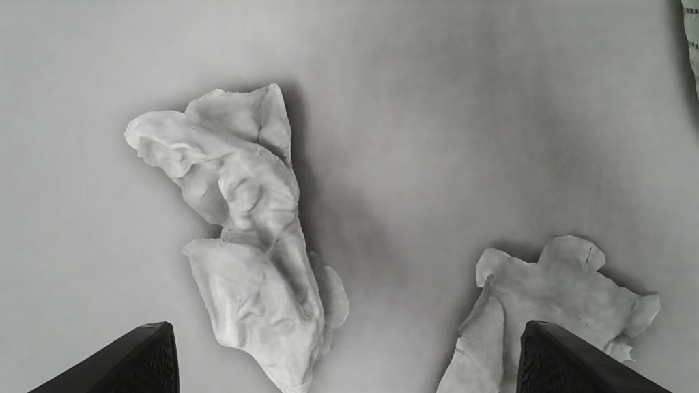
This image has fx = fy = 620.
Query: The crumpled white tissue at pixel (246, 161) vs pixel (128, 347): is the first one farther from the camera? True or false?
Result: true
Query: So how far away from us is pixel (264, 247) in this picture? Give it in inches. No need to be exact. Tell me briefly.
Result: The camera is separated from pixel (264, 247) by 8 inches.
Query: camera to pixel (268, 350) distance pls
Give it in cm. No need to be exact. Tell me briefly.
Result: The z-distance from the camera to pixel (268, 350) is 20 centimeters.
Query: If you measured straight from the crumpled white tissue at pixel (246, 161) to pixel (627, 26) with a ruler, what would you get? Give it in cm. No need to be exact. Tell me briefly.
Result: From the crumpled white tissue at pixel (246, 161) to pixel (627, 26) it is 13 centimeters.
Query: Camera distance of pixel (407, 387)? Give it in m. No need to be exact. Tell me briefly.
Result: The range from the camera to pixel (407, 387) is 0.22 meters.
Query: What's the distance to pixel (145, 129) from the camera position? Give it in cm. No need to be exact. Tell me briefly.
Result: The range from the camera to pixel (145, 129) is 17 centimeters.
